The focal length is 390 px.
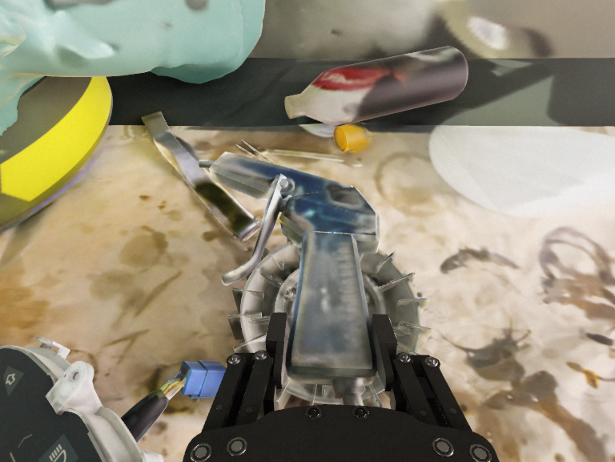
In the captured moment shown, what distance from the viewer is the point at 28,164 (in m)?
0.334

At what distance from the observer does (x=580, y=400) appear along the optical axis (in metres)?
0.284

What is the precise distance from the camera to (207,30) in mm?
376

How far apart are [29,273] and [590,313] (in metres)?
0.472

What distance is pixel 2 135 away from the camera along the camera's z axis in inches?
12.06

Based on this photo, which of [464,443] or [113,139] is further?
[113,139]

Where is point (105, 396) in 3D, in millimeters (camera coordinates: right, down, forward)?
(-139, 113, 266)

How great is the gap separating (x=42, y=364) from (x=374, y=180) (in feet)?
1.066

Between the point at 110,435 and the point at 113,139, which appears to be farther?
the point at 113,139

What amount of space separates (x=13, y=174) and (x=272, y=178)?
9.71 inches

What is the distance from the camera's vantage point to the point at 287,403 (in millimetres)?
281

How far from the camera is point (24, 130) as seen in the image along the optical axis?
32.0 centimetres

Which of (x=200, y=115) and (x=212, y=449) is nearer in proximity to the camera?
(x=212, y=449)

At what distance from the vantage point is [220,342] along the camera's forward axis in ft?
1.001

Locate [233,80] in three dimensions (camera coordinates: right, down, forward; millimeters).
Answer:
(-101, -205, 528)

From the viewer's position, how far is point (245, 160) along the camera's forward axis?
24.0 cm

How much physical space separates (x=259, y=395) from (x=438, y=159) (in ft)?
1.206
